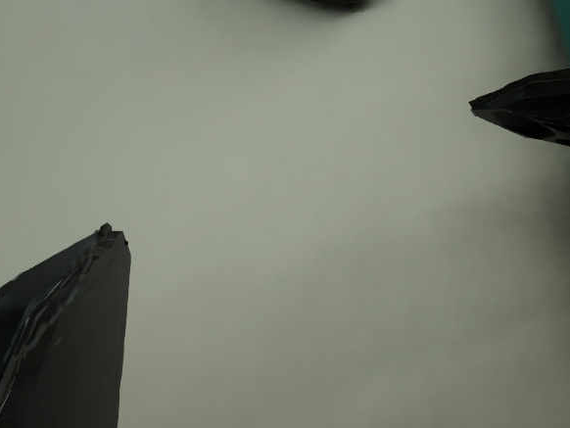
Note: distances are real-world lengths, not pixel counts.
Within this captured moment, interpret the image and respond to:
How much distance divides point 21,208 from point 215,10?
14.8 centimetres

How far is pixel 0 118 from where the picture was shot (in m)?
0.286

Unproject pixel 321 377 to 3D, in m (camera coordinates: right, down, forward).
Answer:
(0.017, 0.077, 0.260)

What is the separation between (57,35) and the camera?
30.0 cm

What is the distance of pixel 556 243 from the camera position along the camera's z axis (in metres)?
0.281

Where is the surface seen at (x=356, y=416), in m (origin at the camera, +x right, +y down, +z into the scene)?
(0.033, 0.094, 0.256)

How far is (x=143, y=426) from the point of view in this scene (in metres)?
0.252

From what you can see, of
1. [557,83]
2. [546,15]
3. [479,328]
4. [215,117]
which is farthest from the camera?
[546,15]

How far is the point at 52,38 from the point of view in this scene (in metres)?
0.299

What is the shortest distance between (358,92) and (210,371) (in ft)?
0.536

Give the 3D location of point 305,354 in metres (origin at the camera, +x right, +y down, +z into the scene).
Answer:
(0.010, 0.067, 0.262)

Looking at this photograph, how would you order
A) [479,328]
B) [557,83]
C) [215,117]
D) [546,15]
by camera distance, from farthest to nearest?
[546,15] → [215,117] → [479,328] → [557,83]

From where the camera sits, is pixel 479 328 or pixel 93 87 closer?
pixel 479 328

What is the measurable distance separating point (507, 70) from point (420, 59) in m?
0.049

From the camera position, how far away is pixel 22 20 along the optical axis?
0.301 meters

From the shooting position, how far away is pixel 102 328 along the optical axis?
8.1 centimetres

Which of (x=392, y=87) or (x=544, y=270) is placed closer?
(x=544, y=270)

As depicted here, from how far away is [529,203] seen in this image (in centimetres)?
28.6

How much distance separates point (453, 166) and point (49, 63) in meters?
0.222

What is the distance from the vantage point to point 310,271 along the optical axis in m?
0.273

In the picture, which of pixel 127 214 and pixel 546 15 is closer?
pixel 127 214

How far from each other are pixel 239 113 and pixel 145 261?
0.091 meters

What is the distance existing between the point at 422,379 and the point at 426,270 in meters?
0.052
